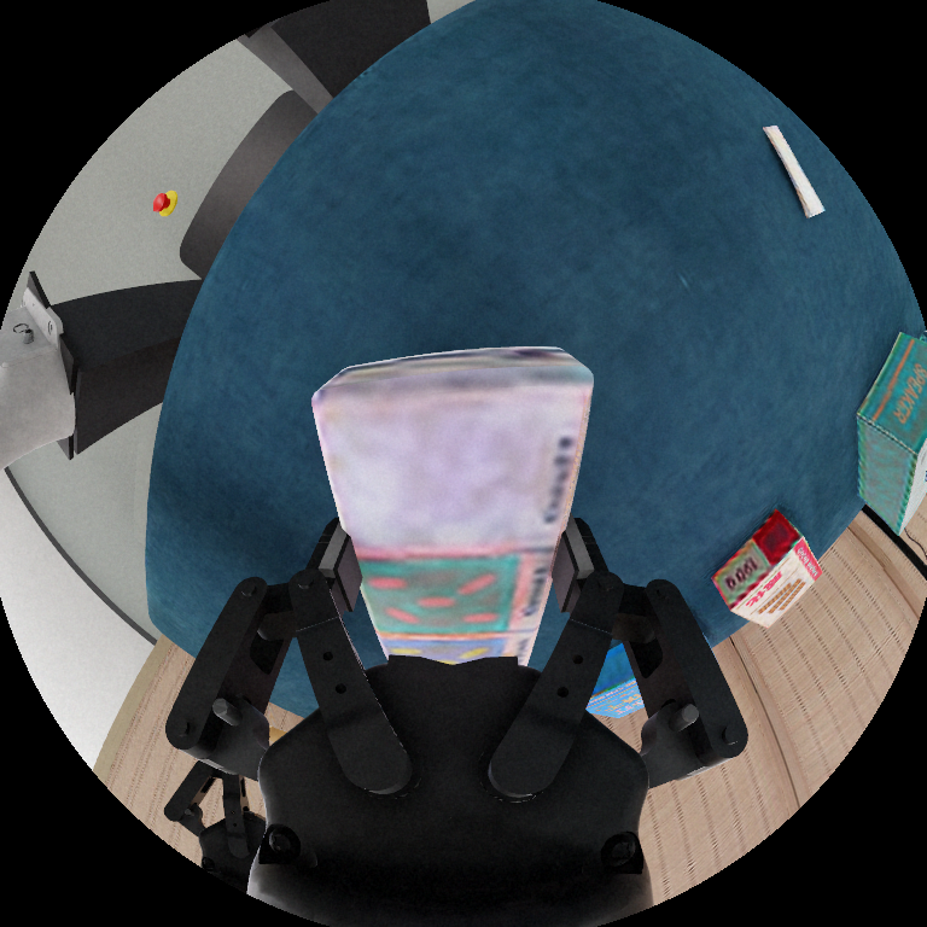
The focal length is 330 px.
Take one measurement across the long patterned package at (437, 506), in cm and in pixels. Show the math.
Real span: about 7.4 cm
Endpoints: (337, 506), (570, 506)
Span in the image = 570 - 337 = 233 px
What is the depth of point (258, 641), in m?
0.084
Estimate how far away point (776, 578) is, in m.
0.211
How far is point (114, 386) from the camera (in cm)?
23.8
